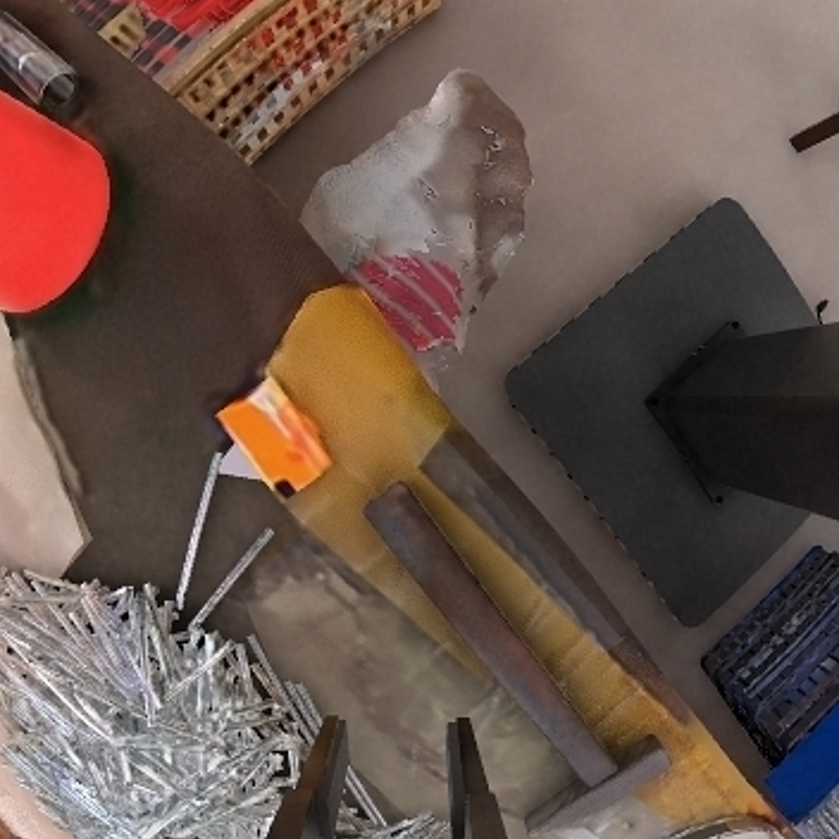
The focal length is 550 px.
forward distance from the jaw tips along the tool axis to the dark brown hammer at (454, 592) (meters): 0.044
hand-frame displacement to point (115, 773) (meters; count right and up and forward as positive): -0.121, -0.046, 0.020
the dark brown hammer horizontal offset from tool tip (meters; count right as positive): 0.019
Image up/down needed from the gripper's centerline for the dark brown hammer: up
